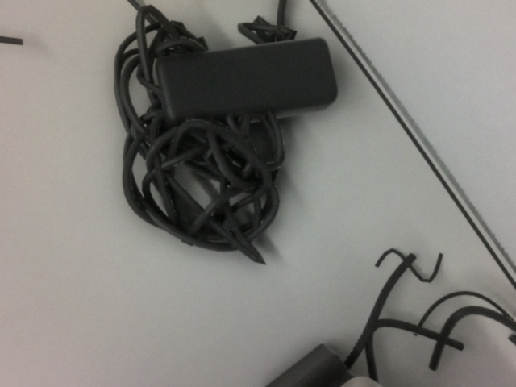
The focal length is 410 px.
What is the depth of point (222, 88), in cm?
24.3
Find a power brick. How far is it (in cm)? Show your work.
Position in the image: (256, 70)
Endpoints: (162, 95), (334, 72)
Apparent size = √((334 − 162)² + (95 − 72)²) = 174 px
Actual size ≈ 10.6 cm
Depth = focal length × actual size / apparent size = 410 × 10.6 / 174 = 25.0 cm
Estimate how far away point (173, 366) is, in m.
0.253
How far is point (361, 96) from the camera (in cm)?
29.2
